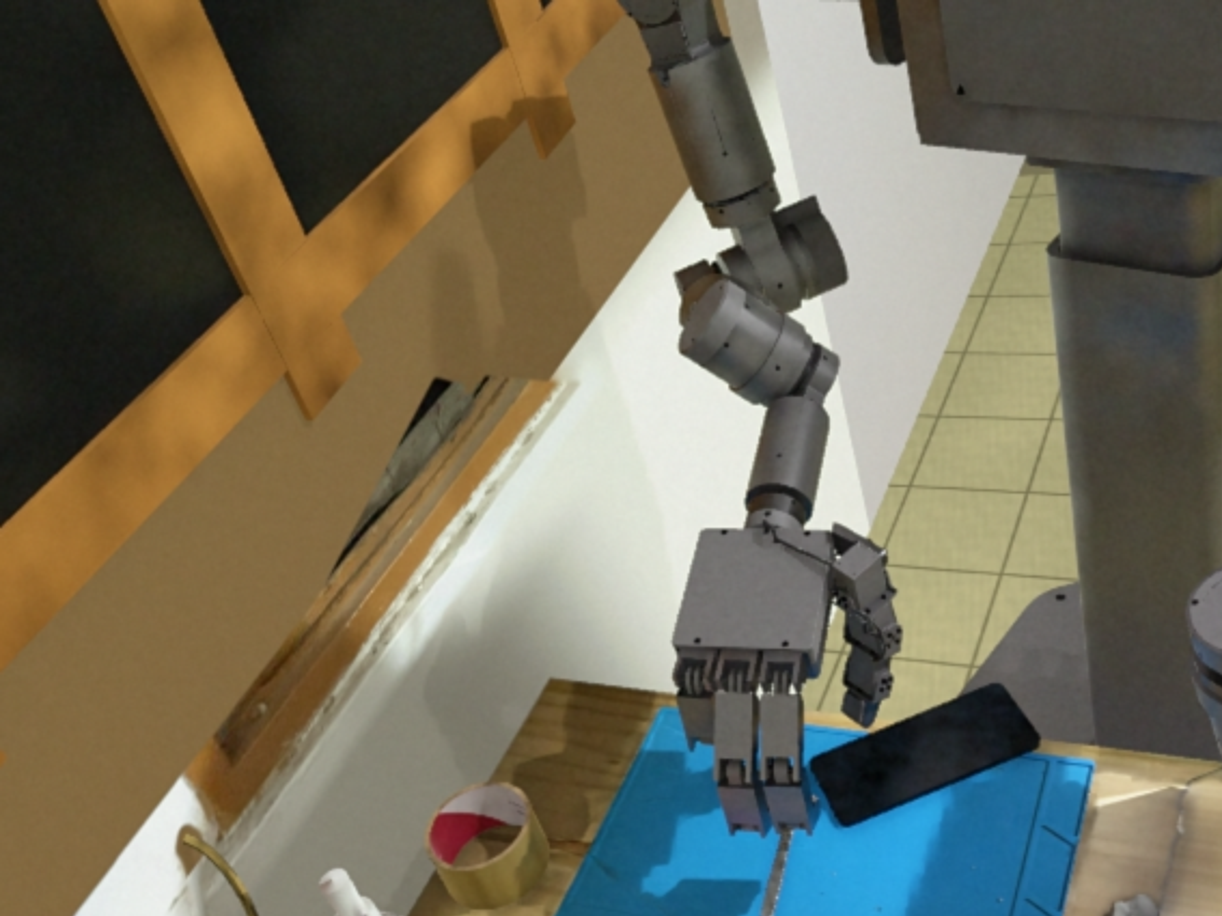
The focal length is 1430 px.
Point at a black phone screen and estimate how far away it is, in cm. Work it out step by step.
Position in the image: (942, 751)
Endpoints: (823, 794), (1023, 712)
Size in pixels = √((1023 − 823)² + (794 − 712)²) = 216 px
Physical size ≈ 16.2 cm
Distance from the camera = focal length × physical size ÷ size in pixels = 1430 × 16.2 ÷ 216 = 107.2 cm
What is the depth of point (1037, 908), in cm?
94.8
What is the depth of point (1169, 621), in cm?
129.8
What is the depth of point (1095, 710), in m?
1.444
